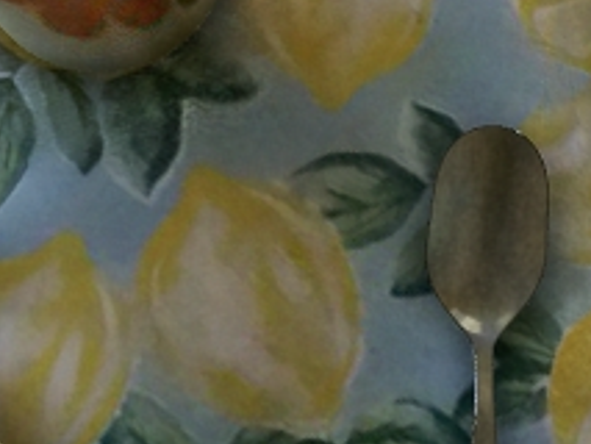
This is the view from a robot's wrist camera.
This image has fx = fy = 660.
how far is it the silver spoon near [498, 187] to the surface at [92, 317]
approx. 0.136m
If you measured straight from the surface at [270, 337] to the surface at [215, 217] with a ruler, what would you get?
approx. 0.044m
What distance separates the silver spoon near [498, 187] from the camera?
approx. 0.204m
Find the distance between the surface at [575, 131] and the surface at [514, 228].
approx. 0.044m
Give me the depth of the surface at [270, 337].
approx. 0.212m
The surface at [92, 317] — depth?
approx. 0.221m
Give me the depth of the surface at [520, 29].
approx. 0.231m
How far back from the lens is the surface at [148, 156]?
approx. 0.234m
